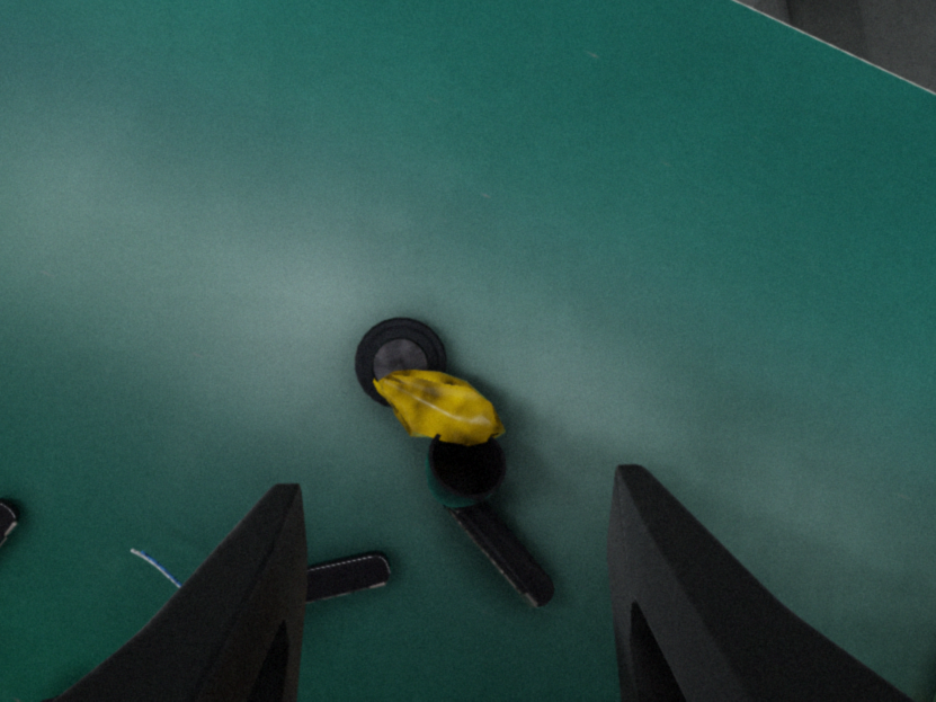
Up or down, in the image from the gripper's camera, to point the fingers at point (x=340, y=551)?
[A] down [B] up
[A] down
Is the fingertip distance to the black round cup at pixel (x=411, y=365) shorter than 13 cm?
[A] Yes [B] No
[A] Yes
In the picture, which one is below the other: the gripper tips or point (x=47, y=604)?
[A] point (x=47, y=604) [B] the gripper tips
[A] point (x=47, y=604)
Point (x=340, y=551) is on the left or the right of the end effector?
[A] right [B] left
[B] left
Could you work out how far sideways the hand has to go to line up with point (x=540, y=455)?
Right by 1.5 cm
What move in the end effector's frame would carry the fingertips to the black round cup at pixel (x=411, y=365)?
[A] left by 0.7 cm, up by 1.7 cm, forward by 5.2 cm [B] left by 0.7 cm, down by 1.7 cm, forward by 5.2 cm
[B] left by 0.7 cm, down by 1.7 cm, forward by 5.2 cm
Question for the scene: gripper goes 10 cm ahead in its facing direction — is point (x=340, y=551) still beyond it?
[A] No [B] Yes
[A] No
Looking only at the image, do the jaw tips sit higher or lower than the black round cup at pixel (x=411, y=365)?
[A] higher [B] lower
[B] lower
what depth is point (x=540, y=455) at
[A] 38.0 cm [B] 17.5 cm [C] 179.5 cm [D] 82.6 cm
[B] 17.5 cm
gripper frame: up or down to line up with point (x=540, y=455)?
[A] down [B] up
[A] down
